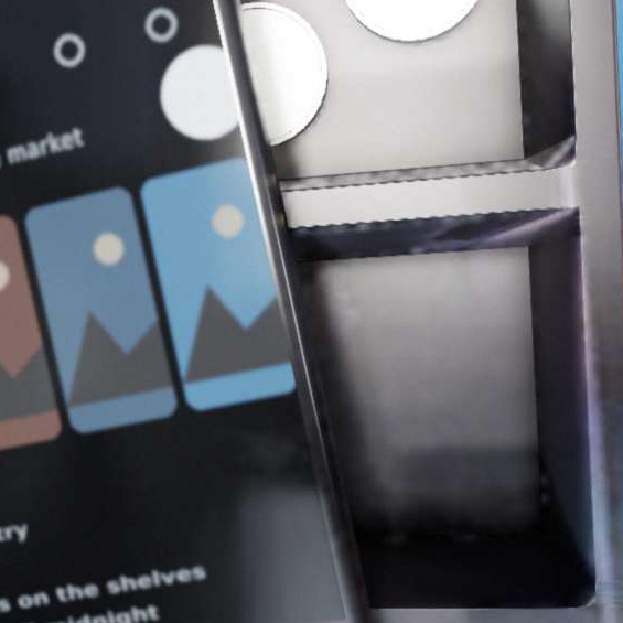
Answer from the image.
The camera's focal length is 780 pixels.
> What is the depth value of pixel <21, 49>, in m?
About 0.111 m.
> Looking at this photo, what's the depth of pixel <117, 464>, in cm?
Somewhere near 11.2 cm.
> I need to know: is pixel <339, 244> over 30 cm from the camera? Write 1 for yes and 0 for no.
0
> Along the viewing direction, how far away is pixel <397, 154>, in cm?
I'd estimate 13.2 cm.
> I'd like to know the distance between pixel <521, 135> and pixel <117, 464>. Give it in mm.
roughly 82 mm
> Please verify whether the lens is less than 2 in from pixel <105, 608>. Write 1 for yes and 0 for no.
0
